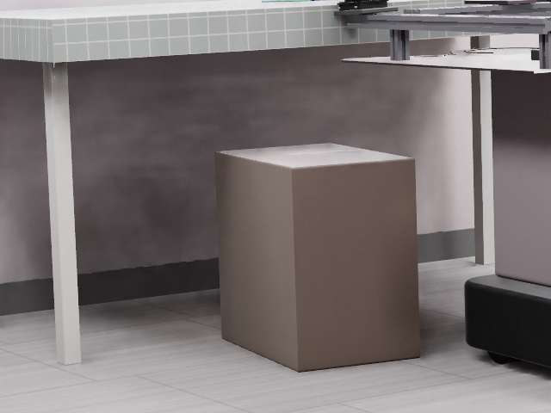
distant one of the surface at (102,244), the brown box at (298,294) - the surface at (102,244)
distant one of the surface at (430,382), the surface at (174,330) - the surface at (174,330)
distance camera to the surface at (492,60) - 4.3 meters
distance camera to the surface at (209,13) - 4.4 meters
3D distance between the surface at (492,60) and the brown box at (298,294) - 0.6 meters
